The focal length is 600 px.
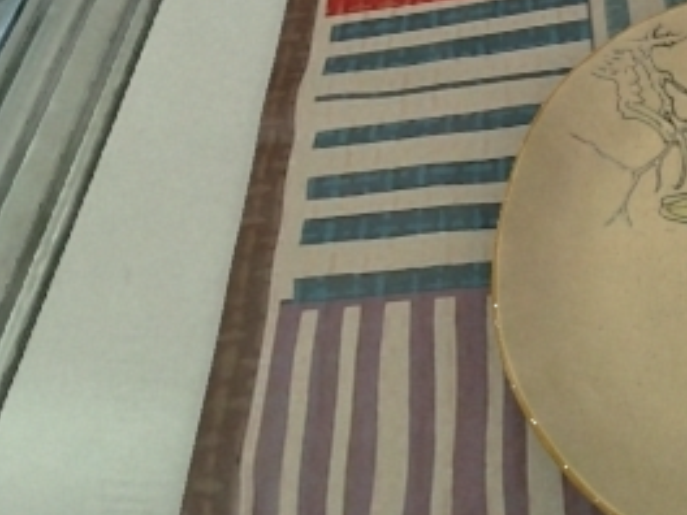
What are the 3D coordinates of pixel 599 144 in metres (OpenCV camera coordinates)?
(0.095, -0.042, 0.202)

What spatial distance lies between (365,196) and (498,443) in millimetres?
114

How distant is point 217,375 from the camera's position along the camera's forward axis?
25.6cm

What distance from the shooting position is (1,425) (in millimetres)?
297

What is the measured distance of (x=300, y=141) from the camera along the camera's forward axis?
11.24 inches

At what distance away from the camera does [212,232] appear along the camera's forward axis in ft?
0.95

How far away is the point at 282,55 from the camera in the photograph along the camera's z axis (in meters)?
0.31

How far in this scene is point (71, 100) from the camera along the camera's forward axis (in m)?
0.36

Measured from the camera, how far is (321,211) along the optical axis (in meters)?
0.27

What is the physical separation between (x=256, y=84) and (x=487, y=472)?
214 millimetres

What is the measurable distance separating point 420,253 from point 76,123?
0.21 meters

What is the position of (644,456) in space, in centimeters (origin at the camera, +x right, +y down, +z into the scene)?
(8.7, 5.8, 15.8)

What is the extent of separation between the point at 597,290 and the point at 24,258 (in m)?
0.26

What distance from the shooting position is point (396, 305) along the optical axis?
0.765 ft

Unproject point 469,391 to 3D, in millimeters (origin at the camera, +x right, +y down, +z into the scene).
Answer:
(47, 46, 208)

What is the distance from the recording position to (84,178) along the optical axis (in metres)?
0.34
